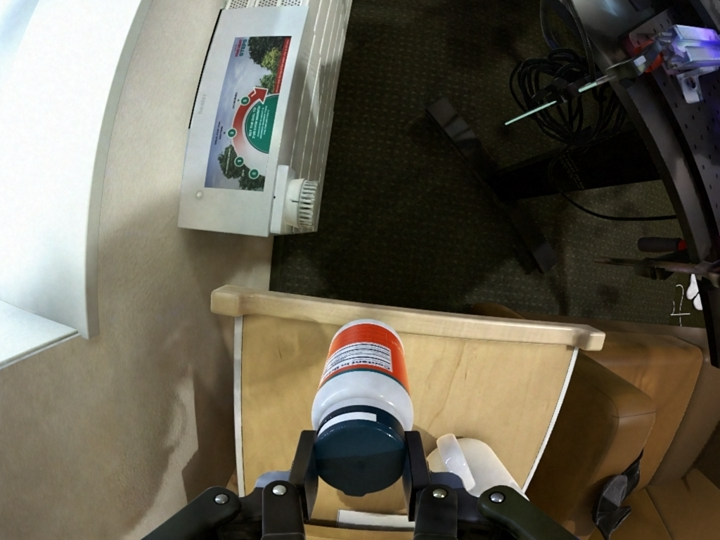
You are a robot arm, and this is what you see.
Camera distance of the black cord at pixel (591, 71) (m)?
Approx. 0.229 metres.

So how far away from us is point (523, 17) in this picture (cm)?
Approx. 87.1 centimetres.

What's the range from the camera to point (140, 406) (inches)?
Approx. 11.8 inches.

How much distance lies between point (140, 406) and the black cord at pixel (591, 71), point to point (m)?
Approx. 0.586 metres.

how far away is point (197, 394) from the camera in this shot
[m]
Approx. 0.456 metres.

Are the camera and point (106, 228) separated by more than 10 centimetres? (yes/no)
Yes.

